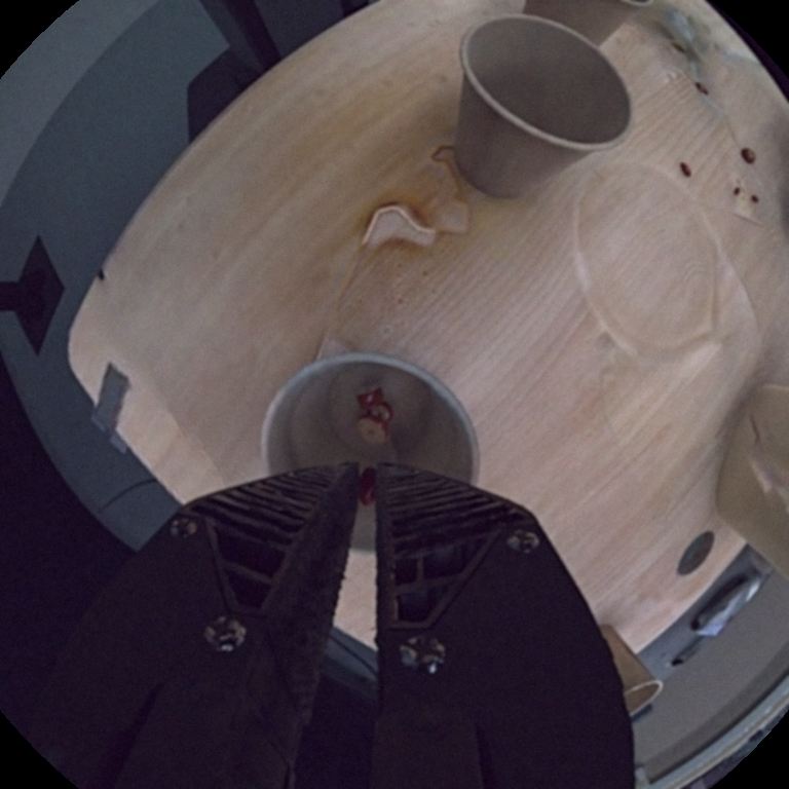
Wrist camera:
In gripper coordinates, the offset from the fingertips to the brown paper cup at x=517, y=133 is 2 inches to the right, 5 inches up and 1 inch forward.
